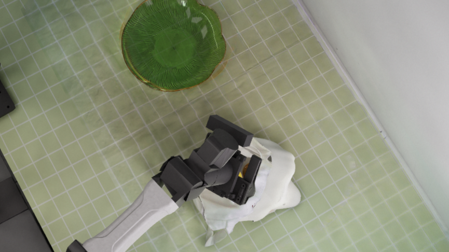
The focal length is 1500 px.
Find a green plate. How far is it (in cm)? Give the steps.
Position in the image: (163, 50)
Opposite edges: (121, 46), (226, 46)
Apparent size = 226 - 121 = 105 px
True size ~ 23.2 cm
Distance = focal length * true size / apparent size = 1500 * 23.2 / 105 = 331.4 cm
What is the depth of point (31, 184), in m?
3.271
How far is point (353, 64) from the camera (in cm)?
322.5
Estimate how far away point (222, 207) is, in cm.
313.4
